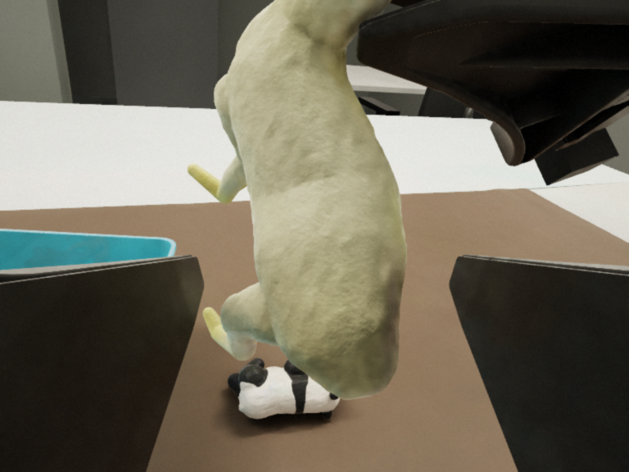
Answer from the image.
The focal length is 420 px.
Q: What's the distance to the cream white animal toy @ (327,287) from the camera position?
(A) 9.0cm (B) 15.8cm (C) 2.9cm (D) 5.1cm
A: A
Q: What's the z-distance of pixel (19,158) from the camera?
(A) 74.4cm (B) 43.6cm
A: A
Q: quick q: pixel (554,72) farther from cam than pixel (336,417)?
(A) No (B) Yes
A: A
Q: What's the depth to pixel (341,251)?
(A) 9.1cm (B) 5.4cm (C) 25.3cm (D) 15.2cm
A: A
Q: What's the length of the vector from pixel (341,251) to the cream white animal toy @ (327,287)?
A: 0.8cm
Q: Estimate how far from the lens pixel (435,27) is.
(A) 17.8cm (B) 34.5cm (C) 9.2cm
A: C
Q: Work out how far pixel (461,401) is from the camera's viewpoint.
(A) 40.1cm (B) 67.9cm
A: A
